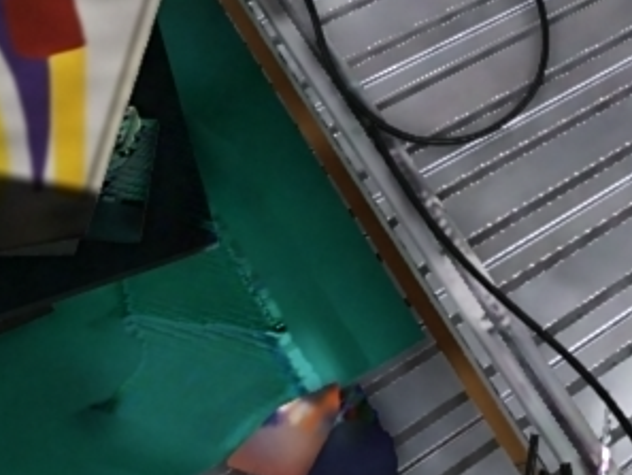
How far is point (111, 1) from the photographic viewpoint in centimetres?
63.1

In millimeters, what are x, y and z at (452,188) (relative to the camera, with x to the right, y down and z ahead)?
(98, -35, 651)

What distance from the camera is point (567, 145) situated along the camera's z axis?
657mm

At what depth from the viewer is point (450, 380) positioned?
2.191ft

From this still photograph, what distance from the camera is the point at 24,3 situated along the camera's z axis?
63.0 cm

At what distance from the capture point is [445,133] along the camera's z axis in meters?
0.664

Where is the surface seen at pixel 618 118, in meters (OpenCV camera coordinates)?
(0.227, -0.090, 0.665)

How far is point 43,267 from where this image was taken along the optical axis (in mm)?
614

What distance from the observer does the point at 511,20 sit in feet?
2.258

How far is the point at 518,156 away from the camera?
0.660 m

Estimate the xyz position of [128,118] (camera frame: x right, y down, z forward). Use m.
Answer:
(-0.114, -0.076, 0.612)

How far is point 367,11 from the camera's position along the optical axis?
27.00 inches
